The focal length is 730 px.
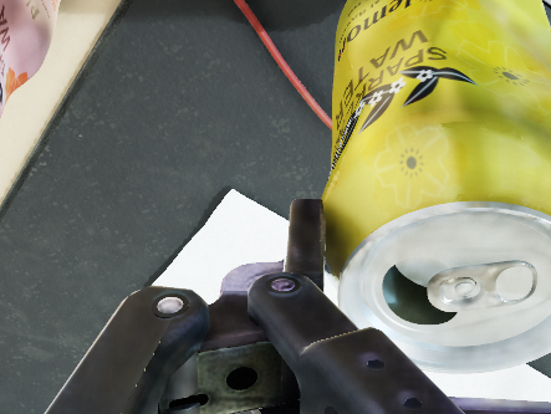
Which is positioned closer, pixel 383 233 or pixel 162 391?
pixel 162 391

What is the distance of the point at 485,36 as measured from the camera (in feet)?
0.567

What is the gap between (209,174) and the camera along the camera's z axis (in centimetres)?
35.5

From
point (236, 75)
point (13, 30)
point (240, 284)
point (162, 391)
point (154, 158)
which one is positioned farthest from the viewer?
point (154, 158)

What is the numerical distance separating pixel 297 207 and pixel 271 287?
38 mm

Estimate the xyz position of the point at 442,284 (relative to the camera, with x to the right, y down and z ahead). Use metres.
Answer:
(0.035, 0.016, 0.151)

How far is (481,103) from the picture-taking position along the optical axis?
0.146 m

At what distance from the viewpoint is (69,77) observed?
332 mm

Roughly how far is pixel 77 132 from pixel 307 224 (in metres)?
0.223

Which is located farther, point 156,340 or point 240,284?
point 240,284

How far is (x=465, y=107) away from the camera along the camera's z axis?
145 mm

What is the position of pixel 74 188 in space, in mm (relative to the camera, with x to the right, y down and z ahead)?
(-100, -9, 366)

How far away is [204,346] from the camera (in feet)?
0.381

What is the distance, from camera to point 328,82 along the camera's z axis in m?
0.321

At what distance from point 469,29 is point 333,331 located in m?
0.095

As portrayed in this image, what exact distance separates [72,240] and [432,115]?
0.926 ft

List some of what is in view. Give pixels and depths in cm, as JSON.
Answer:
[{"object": "red cable", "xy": [280, 64], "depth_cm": 31.2}, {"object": "yellow soda can", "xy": [440, 179], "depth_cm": 13.9}]

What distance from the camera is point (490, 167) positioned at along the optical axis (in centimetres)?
13.8
